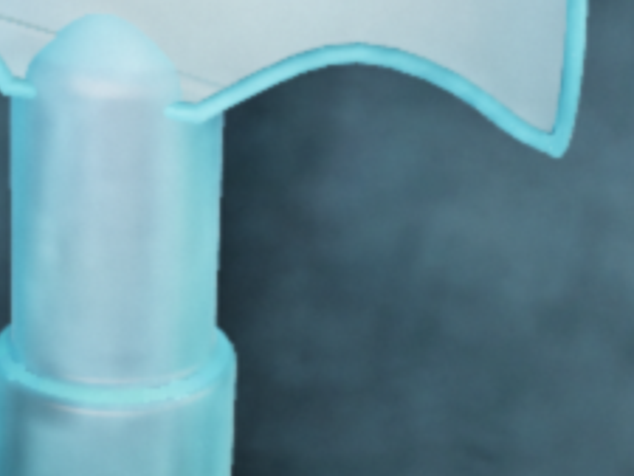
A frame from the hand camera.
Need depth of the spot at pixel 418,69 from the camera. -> 11.9 cm.
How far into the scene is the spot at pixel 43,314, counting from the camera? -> 12.7 cm.
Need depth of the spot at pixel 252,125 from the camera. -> 15.2 cm.
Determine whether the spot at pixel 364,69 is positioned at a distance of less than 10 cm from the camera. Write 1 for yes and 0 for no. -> 0
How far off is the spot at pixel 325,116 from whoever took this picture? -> 15.2 cm.
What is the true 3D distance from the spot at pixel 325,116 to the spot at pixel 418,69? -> 3.4 cm.
